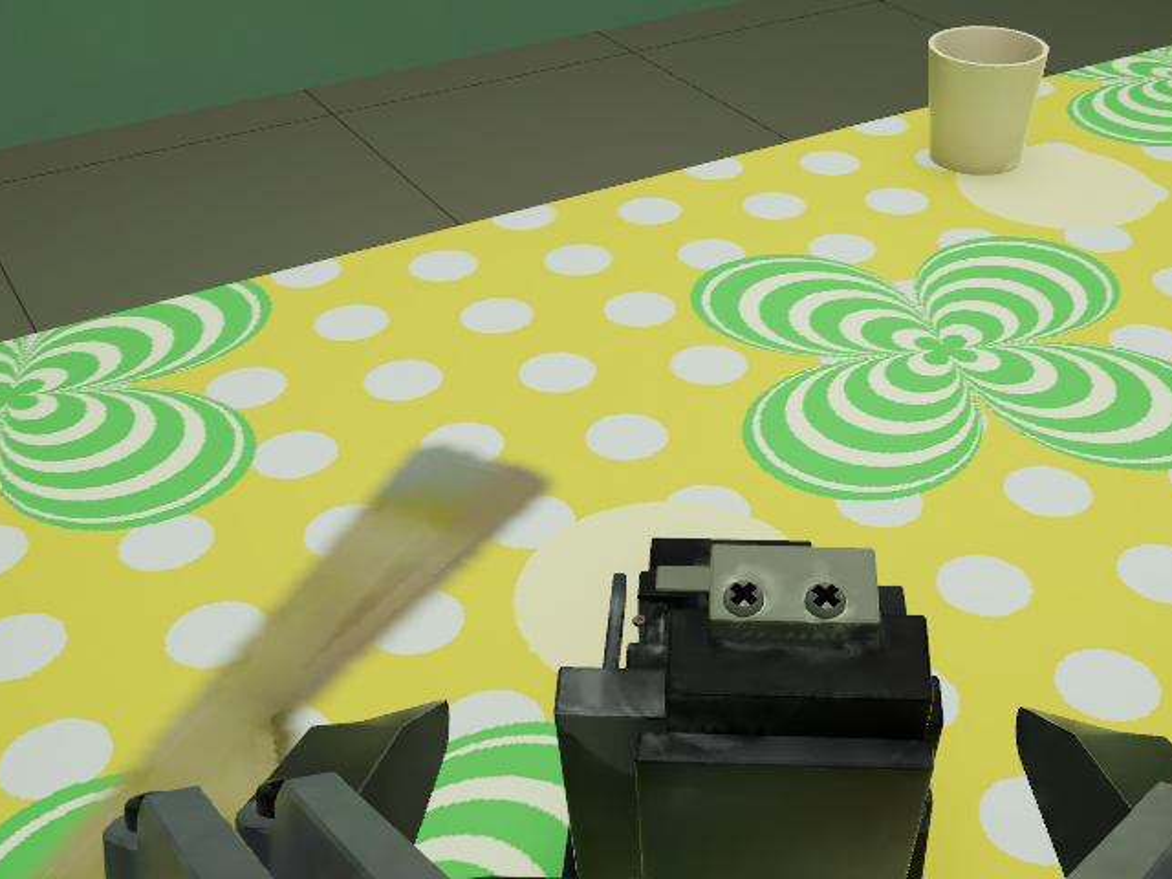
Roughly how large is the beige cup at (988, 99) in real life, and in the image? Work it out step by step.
Real span: about 6.6 cm
Edges: (988, 27), (988, 175)
Span in pixels = 175 - 27 = 148 px
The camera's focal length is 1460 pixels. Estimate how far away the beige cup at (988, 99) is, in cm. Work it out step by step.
Distance = focal length * real span / span in pixels = 1460 * 6.6 / 148 = 65.1 cm
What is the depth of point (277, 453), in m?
0.45
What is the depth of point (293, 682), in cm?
36.8
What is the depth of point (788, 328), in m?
0.52
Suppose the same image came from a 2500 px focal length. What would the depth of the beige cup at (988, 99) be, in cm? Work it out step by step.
Distance = focal length * real span / span in pixels = 2500 * 6.6 / 148 = 111.5 cm
